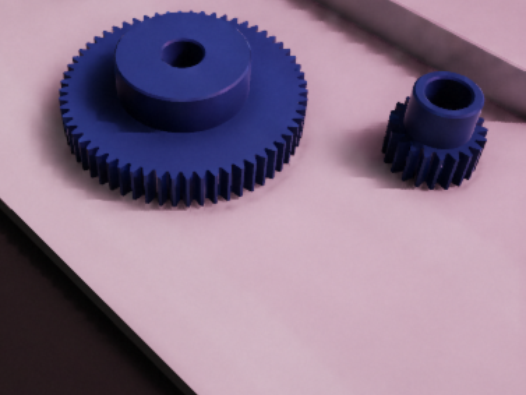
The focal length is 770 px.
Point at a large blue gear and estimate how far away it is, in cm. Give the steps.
Position in the image: (165, 101)
Edge pixels: (63, 121), (306, 96)
Size in pixels = sqrt((306 - 63)^2 + (121 - 96)^2) = 244 px
True size: about 6.0 cm
Depth = focal length * true size / size in pixels = 770 * 6.0 / 244 = 18.9 cm
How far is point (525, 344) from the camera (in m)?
0.154
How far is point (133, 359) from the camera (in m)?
0.161
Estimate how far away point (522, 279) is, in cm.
16.4
